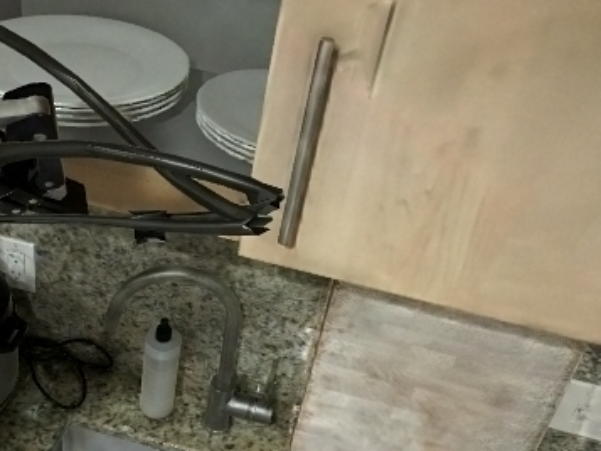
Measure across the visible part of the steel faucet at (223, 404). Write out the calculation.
Physical size ≈ 8.4 cm
Edges: (207, 402), (254, 410)
Apparent size = √((254 − 207)² + (410 − 402)²) = 48 px
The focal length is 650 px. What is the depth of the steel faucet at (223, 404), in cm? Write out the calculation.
Depth = focal length × physical size ÷ apparent size = 650 × 8.4 ÷ 48 = 113.8 cm
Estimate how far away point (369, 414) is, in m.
1.07
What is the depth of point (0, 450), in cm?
108.8
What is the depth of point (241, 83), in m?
0.79
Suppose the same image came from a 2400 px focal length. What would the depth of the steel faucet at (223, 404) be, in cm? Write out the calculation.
Depth = focal length × physical size ÷ apparent size = 2400 × 8.4 ÷ 48 = 420.0 cm
